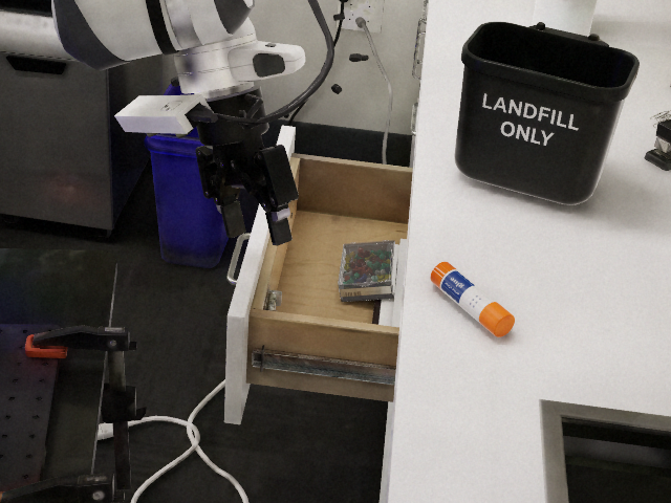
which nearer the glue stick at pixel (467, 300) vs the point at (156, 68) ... The glue stick at pixel (467, 300)
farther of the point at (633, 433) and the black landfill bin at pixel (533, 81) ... The black landfill bin at pixel (533, 81)
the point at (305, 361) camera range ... 1.26 m
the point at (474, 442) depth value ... 0.99 m
